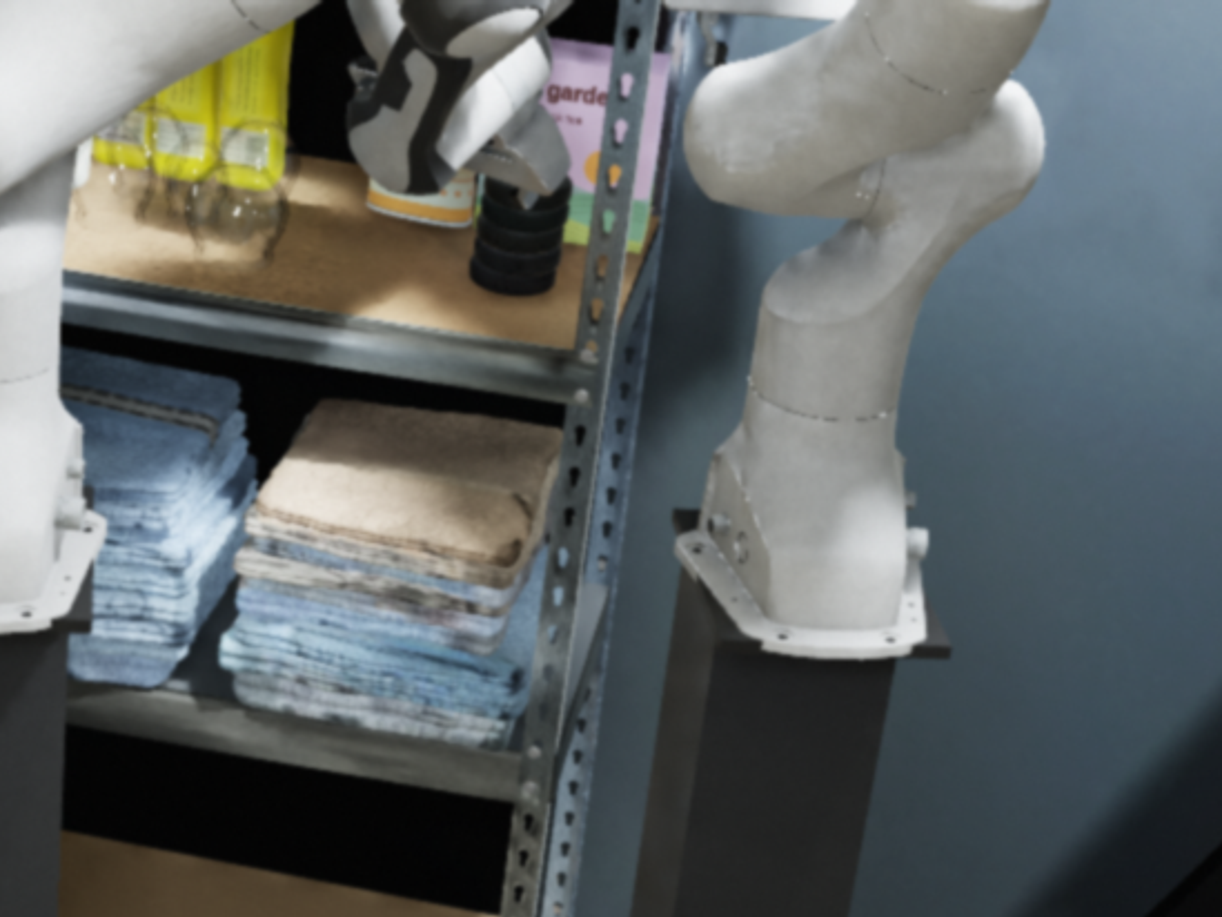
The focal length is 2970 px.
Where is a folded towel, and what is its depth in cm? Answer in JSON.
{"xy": [314, 706], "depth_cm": 272.3}
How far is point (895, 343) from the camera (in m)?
2.12
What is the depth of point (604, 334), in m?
2.53
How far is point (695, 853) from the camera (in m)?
2.27
